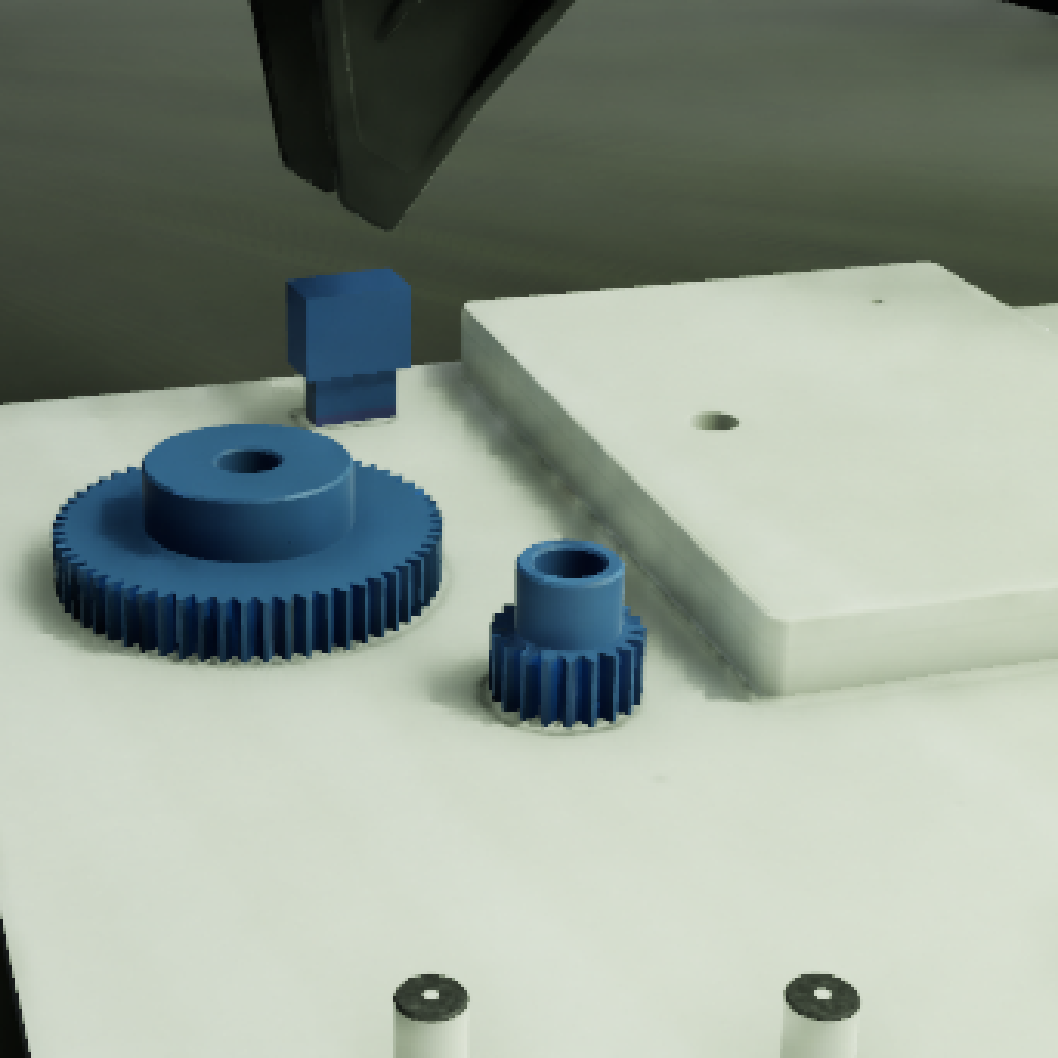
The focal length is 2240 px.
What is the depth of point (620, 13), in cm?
83.4
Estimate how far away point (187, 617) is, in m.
0.333
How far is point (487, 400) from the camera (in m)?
0.436
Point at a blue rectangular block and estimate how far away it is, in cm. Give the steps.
Pixel: (351, 348)
Edge pixels: (346, 272), (354, 419)
Apparent size = sqrt((354 - 346)**2 + (419 - 272)**2) = 147 px
True size ~ 2.8 cm
Distance from the camera = focal length * true size / apparent size = 2240 * 2.8 / 147 = 42.7 cm
